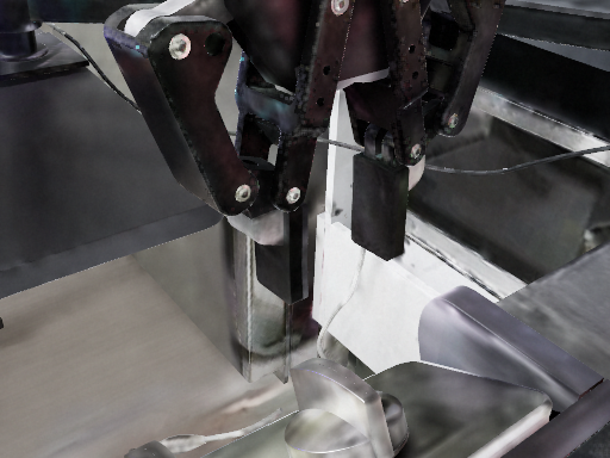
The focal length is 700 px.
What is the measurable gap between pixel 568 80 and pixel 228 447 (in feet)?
2.451

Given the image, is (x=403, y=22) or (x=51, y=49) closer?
(x=403, y=22)

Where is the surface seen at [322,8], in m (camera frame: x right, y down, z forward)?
(0.005, -0.059, 0.188)

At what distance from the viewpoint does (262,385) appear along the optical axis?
5.072 ft

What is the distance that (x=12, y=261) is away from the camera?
35.9cm

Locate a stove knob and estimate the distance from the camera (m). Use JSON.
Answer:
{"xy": [340, 419], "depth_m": 0.280}

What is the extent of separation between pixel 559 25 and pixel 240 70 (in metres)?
0.340

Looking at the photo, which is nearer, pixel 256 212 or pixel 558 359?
pixel 256 212

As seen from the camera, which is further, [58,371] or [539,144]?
[58,371]

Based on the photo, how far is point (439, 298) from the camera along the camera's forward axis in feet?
1.156

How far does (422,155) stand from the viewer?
0.804 ft

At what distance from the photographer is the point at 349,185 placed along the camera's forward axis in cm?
129.3

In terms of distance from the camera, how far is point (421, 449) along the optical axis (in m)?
0.277

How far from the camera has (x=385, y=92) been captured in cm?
22.8

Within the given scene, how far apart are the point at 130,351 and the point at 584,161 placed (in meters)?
1.110

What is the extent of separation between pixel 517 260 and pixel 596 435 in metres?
0.815

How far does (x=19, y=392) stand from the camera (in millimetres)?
1505

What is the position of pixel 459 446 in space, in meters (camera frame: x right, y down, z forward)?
(0.060, 0.085, 0.272)
